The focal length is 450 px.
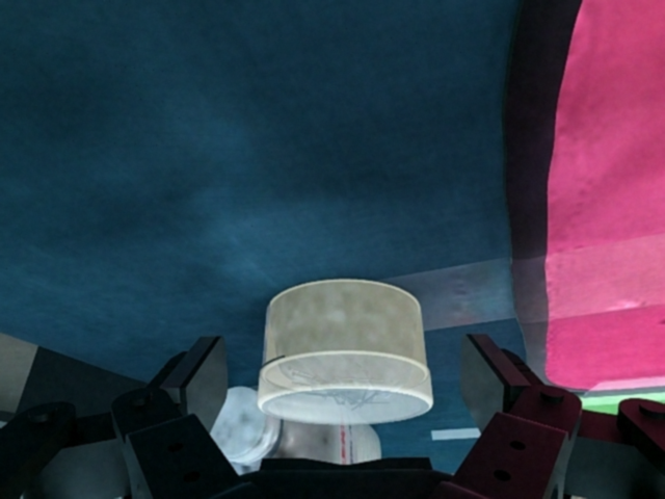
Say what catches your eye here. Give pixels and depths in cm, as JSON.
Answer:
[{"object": "translucent round container", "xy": [390, 326], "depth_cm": 14.4}]

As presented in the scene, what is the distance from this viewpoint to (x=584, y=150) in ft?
0.31

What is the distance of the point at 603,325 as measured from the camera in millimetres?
178

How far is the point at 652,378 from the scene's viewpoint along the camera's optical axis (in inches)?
9.28

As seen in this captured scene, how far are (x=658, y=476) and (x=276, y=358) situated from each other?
3.90 inches

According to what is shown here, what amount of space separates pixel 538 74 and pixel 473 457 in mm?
65

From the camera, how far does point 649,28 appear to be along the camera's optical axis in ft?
0.23

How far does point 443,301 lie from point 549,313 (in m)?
0.04

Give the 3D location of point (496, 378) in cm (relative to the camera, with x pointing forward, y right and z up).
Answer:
(11.4, 4.1, -3.2)

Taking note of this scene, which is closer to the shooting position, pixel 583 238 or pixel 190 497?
pixel 190 497

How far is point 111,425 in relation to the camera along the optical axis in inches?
3.99

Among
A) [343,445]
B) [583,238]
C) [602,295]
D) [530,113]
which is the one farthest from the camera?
[343,445]

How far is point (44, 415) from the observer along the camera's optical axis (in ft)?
0.31

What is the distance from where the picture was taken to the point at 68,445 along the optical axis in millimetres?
94

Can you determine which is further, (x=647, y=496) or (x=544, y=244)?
(x=544, y=244)

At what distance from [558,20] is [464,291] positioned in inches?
4.04

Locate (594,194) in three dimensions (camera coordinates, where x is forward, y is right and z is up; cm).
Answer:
(10.8, 6.2, 1.3)

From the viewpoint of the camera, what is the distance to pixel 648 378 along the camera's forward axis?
0.773ft
